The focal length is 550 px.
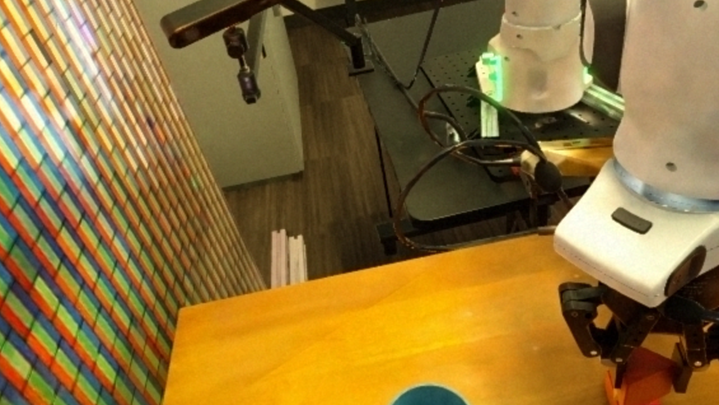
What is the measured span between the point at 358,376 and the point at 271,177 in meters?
1.62

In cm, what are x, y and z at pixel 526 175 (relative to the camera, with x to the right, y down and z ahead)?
(23.4, -4.0, 77.7)

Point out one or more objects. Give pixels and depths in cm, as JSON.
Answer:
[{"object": "red triangular block", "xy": [640, 380], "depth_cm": 44.0}]

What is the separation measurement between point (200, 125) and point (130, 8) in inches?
40.06

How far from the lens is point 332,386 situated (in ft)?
2.02

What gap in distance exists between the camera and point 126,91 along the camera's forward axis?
0.89 metres

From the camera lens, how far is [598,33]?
32.5cm

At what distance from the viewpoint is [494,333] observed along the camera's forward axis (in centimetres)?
63.8

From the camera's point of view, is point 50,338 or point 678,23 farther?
point 50,338

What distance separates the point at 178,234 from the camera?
0.97m

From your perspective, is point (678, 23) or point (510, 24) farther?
point (510, 24)

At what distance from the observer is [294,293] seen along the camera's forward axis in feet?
2.40

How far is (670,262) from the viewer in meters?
0.29

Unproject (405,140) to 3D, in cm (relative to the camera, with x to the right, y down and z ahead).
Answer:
(8.0, -11.2, 97.0)

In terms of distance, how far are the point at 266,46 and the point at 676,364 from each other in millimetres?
1654

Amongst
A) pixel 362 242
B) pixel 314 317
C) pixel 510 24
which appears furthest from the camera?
pixel 362 242

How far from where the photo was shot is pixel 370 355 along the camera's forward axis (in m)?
0.64

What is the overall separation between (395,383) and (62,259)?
392 mm
